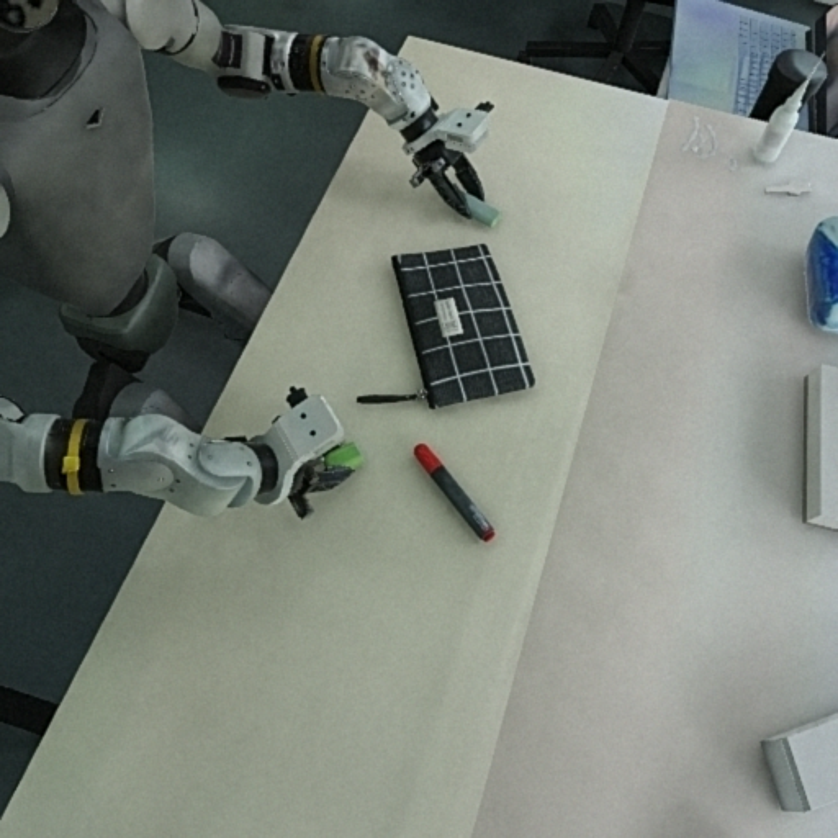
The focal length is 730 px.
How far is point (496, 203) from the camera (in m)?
0.96
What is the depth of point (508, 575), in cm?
74.0
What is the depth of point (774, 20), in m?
1.36
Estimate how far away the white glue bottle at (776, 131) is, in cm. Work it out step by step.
Actual size ≈ 11.7 cm
Opposite edges: (761, 161), (805, 80)
Size in the image = √((805 - 761)² + (161 - 80)²) = 92 px
Distance = focal length · actual size / size in the image = 730 · 11.7 / 92 = 92.8 cm
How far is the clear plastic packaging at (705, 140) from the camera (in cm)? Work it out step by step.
Actual size ≈ 7.5 cm
Opposite edges: (682, 133), (734, 150)
Size in the image = √((734 - 682)² + (150 - 133)²) = 55 px
Distance = focal length · actual size / size in the image = 730 · 7.5 / 55 = 99.5 cm
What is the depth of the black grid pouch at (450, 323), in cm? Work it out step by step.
Actual size ≈ 12.6 cm
Opposite edges: (409, 333), (511, 310)
Size in the image = √((511 - 409)² + (333 - 310)²) = 105 px
Distance = focal length · actual size / size in the image = 730 · 12.6 / 105 = 87.6 cm
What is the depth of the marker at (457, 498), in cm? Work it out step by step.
Actual size ≈ 9.6 cm
Opposite edges: (434, 468), (491, 540)
Size in the image = √((491 - 434)² + (540 - 468)²) = 92 px
Distance = focal length · actual size / size in the image = 730 · 9.6 / 92 = 76.2 cm
